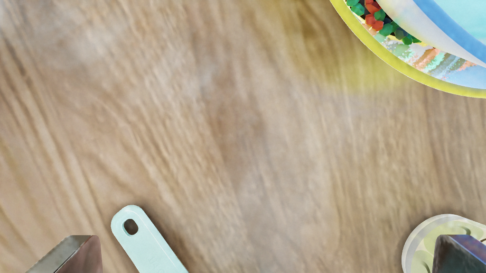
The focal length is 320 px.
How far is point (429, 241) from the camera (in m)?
0.193
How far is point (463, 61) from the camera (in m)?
0.152
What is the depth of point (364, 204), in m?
0.205
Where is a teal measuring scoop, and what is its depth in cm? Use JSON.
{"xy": [146, 258], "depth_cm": 18.1}
